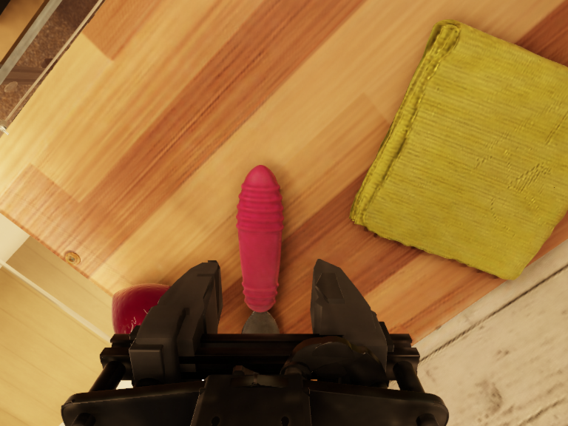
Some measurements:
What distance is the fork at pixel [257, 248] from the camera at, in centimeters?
17.0 centimeters
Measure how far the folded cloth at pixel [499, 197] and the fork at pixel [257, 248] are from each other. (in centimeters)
12.5 centimeters
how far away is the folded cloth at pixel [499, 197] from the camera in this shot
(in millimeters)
170 millimeters
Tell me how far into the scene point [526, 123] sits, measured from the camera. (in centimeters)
15.8 centimeters
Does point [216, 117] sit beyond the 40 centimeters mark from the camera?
no
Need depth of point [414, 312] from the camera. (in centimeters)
20.4 centimeters
